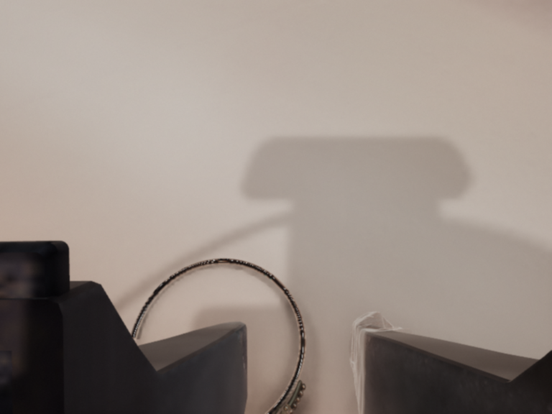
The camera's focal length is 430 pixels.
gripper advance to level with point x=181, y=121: 3 inches
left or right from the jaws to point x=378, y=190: right
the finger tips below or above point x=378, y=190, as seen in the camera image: below
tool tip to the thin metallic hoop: 2 inches
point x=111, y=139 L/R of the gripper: left
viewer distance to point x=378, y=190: 6 inches
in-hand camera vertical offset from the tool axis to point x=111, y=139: up: 2 inches
